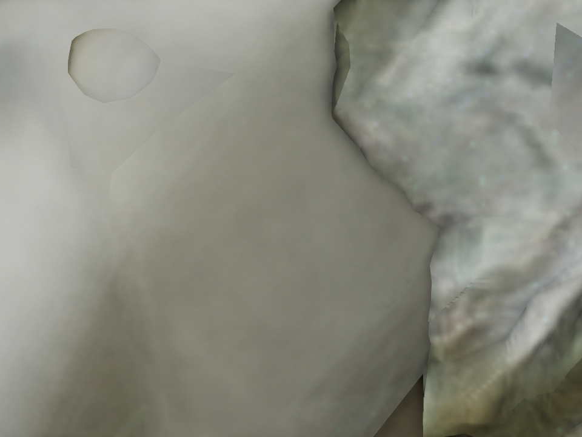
what depth is pixel (300, 256) at
In cm, please. Leave out the unit. Answer: 29.9
What is the distance between the camera and pixel (430, 355), in cm? Leave out the unit. Answer: 32.8
Work out how far pixel (578, 91) is from pixel (300, 256). In cm, please. Leave out the unit. Answer: 6.5
I want to know how far pixel (578, 91) is from the camera. In cm, please. Leave out the unit. Answer: 27.8
Where along the depth axis is pixel (495, 208), counting from the camera, in cm? Leave out the unit. Answer: 30.2
Checking: how far is pixel (59, 230) from my camera right now, in cm? Leave out the unit. Answer: 27.6
Report the depth value at pixel (335, 19). In cm, please. Leave out the unit. Answer: 27.7
Camera distance of pixel (247, 361), in cm? Leave out the unit. Answer: 30.4
